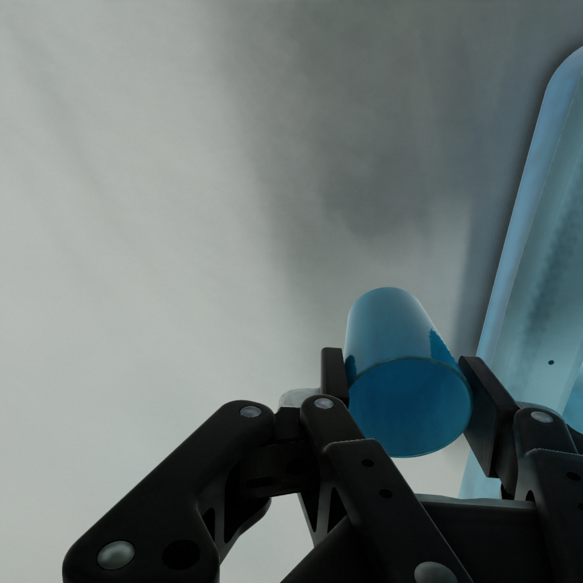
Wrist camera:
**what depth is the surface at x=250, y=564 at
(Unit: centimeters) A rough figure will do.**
43 cm or so.

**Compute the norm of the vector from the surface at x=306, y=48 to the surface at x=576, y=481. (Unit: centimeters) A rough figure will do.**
Roughly 21 cm.

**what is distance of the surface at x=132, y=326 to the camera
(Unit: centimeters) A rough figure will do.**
Depth: 32 cm.

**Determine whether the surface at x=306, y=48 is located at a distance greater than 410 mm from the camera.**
No.

